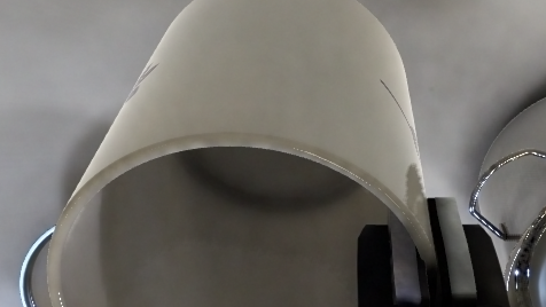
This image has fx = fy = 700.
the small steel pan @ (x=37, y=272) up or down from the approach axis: down
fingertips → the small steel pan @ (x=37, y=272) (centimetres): 20.2
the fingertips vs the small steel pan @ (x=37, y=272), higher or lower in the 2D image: higher
